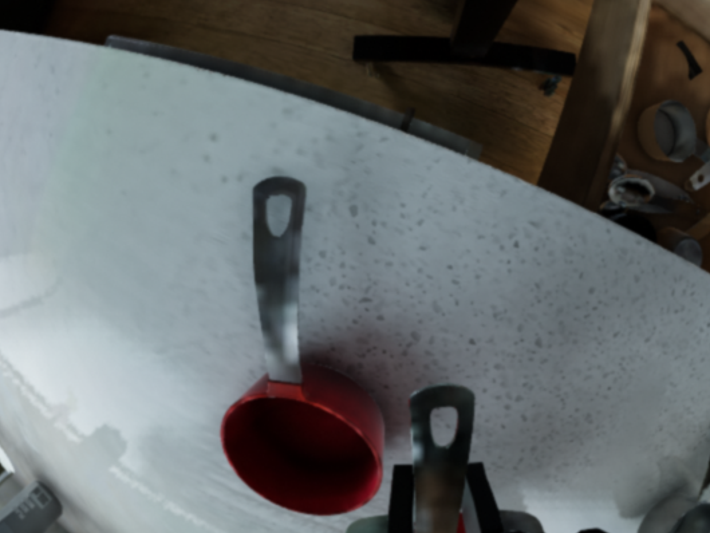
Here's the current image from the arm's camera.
Query: Would the gripper have to move left or right to meet the large red measuring cup at (332,457)?
Result: Left, no doubt.
Query: how far ahead along the gripper direction is the large red measuring cup at (332,457)
(in cm)
Result: I'd say 5.3 cm.
